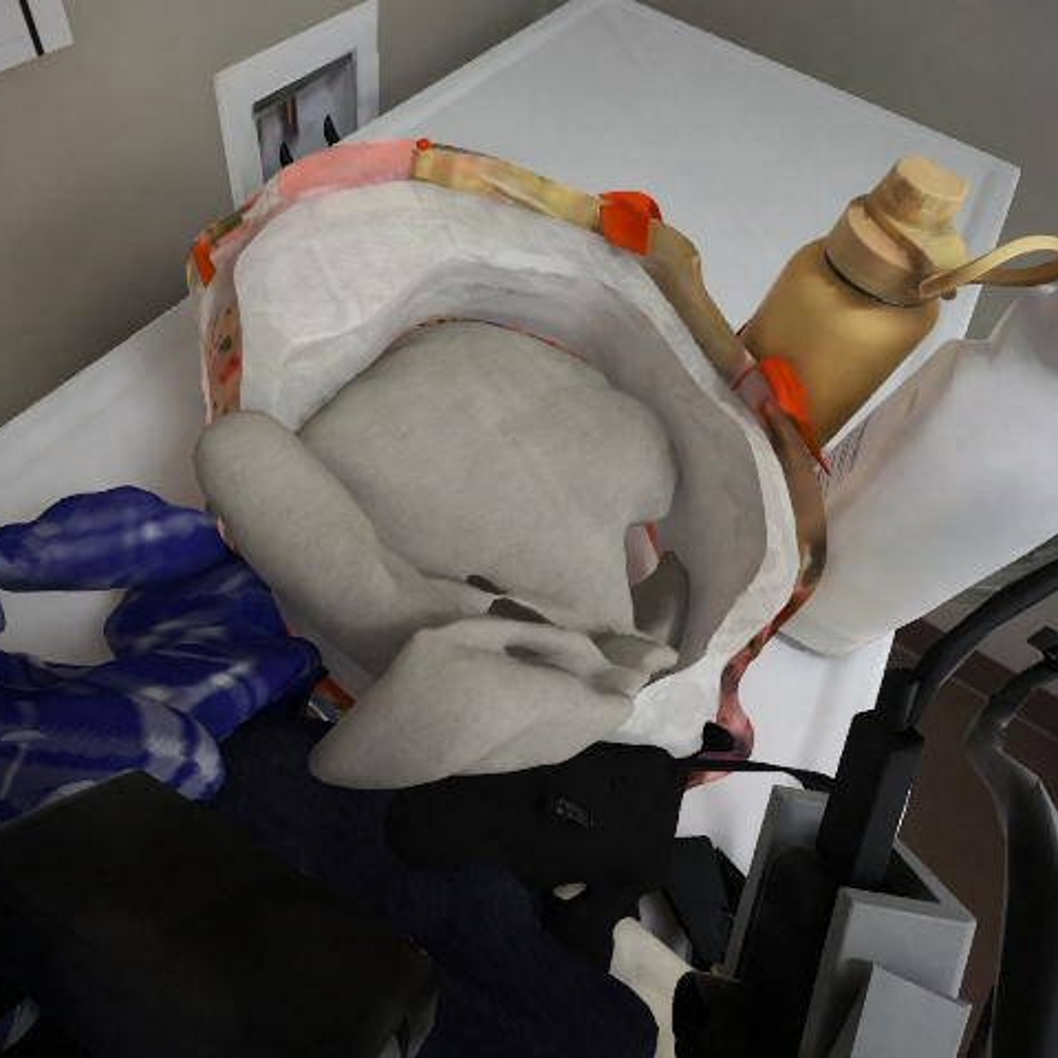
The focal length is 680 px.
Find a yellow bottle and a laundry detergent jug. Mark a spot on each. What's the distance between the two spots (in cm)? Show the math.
Yellow bottle: pixel (865, 281), depth ≈ 36.8 cm
Laundry detergent jug: pixel (1045, 369), depth ≈ 32.0 cm
Difference in the image plane ≈ 8.2 cm
Depth difference = 36.8 - 32.0 = 4.8 cm
Total distance = √(difference in the image plane² + depth difference²) = √(8.2² + 4.8²) = 9.5 cm
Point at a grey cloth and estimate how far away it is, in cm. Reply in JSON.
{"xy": [534, 459], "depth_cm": 41.7}
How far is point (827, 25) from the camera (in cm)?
104.9
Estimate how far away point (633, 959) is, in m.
0.318
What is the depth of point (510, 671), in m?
0.285
